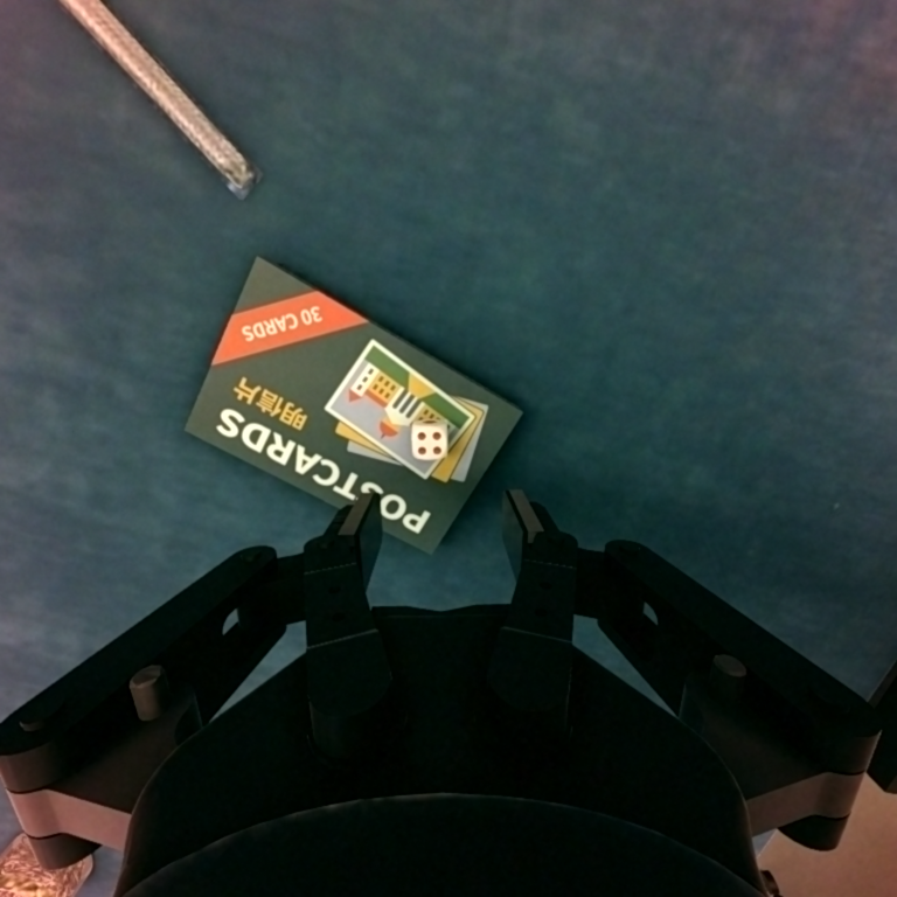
Q: does the long thin tube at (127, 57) fall within 55 centimeters of gripper tips
Write 1 for yes and 0 for no.
A: 1
Q: lateral delta fingertips to the white die
A: Left 0.5 centimeters.
Q: Does the ray from the fingers go within 3.6 centimeters of the dark box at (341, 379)? Write 1 for yes and 0 for no.
A: 0
